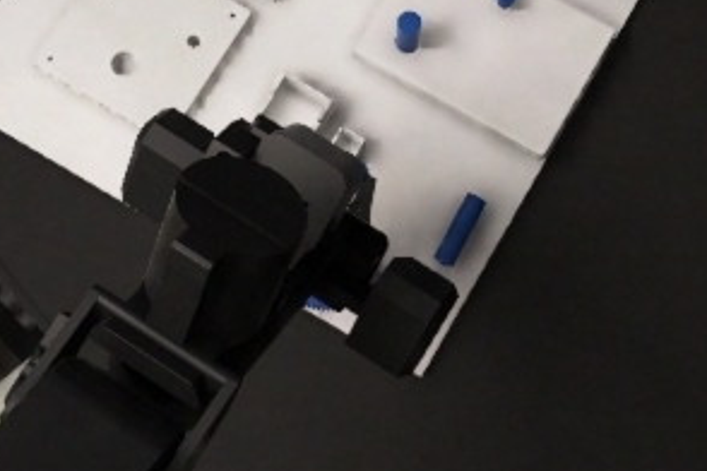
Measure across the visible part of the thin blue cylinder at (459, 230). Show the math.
Actual size ≈ 5.2 cm
Opposite edges: (442, 264), (478, 195)
Size in the image = √((478 - 442)² + (264 - 195)²) = 78 px
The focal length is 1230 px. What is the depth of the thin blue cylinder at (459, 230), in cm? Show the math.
Depth = focal length · actual size / size in the image = 1230 · 5.2 / 78 = 82.0 cm
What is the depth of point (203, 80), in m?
0.833
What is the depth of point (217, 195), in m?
0.507
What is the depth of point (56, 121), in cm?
83.3
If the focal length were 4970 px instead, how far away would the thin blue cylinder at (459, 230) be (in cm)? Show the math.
Depth = focal length · actual size / size in the image = 4970 · 5.2 / 78 = 331.3 cm
